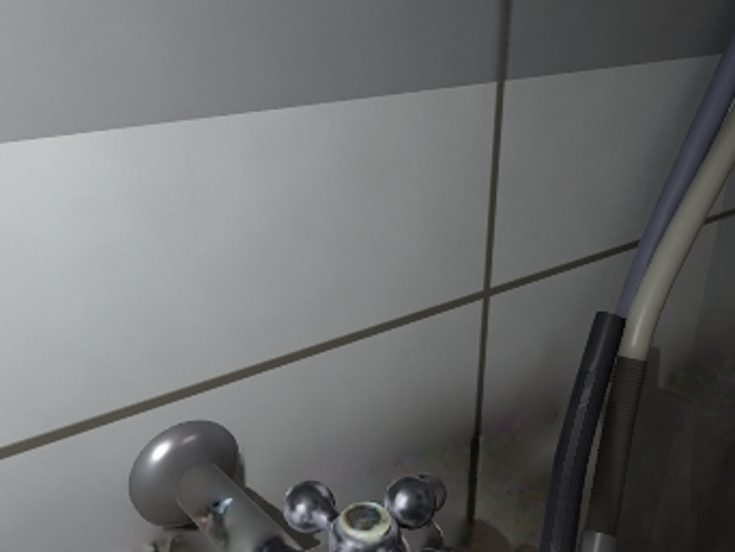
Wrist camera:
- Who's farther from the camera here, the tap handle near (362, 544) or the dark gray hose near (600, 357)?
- The dark gray hose is farther.
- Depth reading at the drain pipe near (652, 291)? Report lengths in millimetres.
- I'd say 390 millimetres.
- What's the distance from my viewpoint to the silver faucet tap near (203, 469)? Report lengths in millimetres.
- Maybe 276 millimetres.
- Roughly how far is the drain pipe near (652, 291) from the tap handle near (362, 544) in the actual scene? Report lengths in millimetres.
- About 270 millimetres.
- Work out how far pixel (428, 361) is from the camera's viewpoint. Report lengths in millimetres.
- Looks like 361 millimetres.
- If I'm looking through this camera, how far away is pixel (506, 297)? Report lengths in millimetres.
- Approximately 382 millimetres.
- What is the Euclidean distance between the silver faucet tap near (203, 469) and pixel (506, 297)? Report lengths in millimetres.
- Roughly 191 millimetres.
